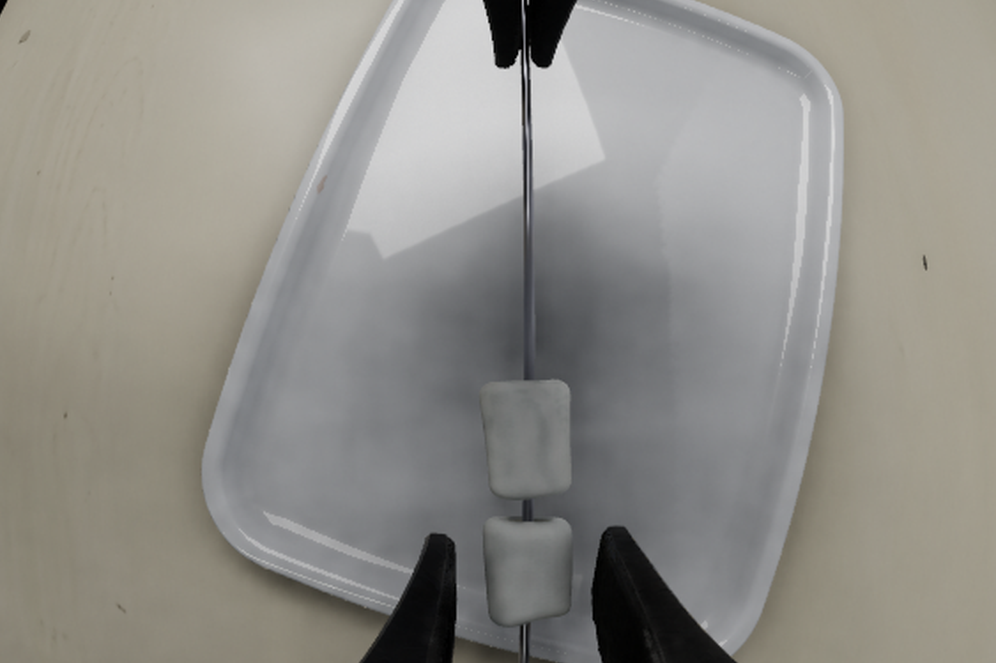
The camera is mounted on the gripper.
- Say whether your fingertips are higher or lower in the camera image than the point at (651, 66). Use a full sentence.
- In the camera image, the fingertips appear lower than the point at (651, 66).
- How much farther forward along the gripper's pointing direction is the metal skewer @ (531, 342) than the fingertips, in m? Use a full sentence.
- Along where the gripper points, the separation between its tips and the metal skewer @ (531, 342) is 0.027 metres.
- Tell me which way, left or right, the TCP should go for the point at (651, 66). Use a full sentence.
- Aligning the TCP with the point at (651, 66) requires a shift to the right.
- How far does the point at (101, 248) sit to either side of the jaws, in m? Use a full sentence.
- Taken left-right from the claw, the point at (101, 248) is located 0.165 metres to the left.
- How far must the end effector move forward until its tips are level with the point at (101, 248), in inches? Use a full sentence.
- The point at (101, 248) lies ahead of the gripper tips, along the gripper axis, by 4.1 inches.
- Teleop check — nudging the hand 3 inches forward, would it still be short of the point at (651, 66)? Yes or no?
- Yes.
